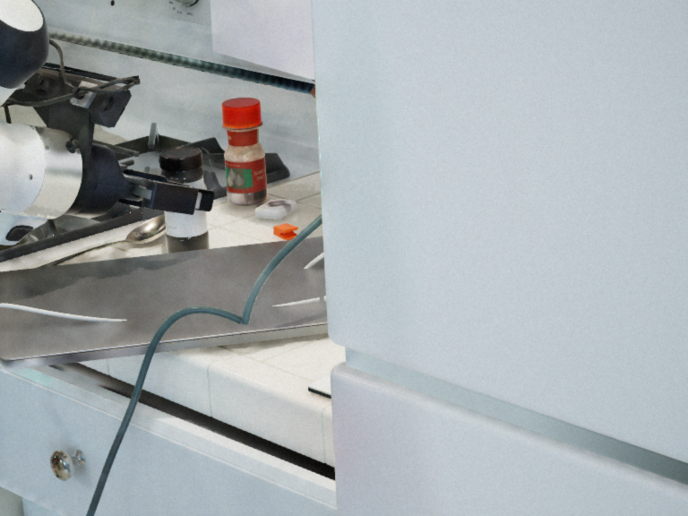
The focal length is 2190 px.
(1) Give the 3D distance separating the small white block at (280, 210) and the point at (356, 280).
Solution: Roughly 0.92 metres in a straight line.
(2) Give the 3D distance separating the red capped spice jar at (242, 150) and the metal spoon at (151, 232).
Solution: Roughly 0.14 metres in a straight line.
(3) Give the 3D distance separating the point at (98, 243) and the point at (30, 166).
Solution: Roughly 0.27 metres in a straight line.
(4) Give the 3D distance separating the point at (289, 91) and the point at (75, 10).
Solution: Roughly 0.36 metres in a straight line.
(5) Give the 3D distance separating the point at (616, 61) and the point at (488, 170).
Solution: Roughly 0.13 metres in a straight line.
